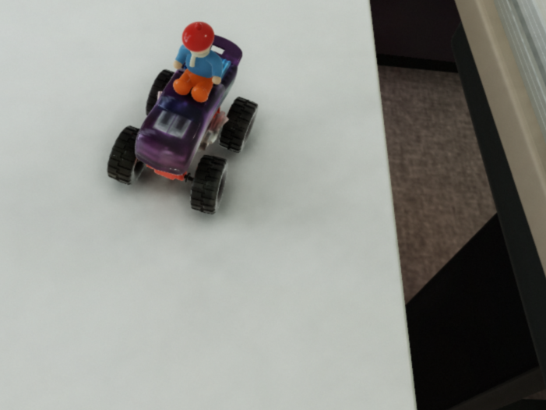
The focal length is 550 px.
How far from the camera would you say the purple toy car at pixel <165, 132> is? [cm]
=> 23.4
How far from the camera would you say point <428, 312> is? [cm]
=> 58.7
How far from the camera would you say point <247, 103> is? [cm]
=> 27.1
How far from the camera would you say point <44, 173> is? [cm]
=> 26.3
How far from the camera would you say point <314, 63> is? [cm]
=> 33.0
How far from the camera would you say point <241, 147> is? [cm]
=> 27.4
